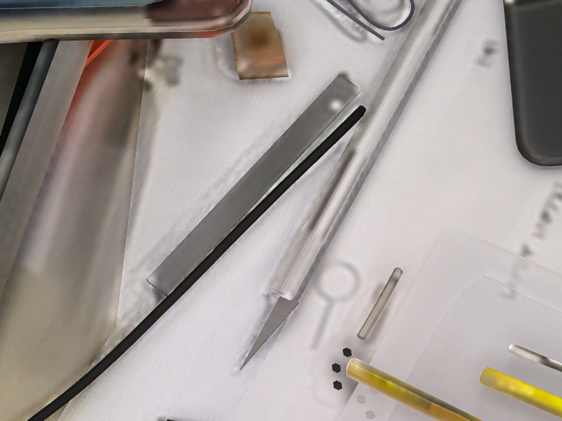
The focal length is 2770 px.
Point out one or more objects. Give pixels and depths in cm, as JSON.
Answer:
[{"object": "small grey rod", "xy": [371, 322], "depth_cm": 75.0}, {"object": "gold tweezers", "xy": [385, 385], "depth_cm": 71.8}]

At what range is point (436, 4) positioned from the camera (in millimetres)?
786

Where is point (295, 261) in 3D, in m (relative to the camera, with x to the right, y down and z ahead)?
(0.004, 0.014, 0.754)

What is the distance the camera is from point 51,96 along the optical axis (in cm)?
74.2

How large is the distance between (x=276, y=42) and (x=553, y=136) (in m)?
0.082

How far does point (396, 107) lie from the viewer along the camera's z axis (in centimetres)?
77.7

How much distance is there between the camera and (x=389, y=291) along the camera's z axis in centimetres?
75.4

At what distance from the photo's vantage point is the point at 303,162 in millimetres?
772

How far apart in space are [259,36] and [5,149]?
0.098m

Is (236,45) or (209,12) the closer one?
(209,12)

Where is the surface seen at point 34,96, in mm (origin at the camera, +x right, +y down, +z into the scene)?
(-64, -30, 722)

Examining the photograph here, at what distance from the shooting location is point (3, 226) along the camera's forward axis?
72.5 cm

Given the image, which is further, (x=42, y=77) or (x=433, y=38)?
(x=433, y=38)

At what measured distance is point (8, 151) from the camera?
715mm

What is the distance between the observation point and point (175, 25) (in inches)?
28.41

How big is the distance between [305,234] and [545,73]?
83mm

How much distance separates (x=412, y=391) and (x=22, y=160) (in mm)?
118
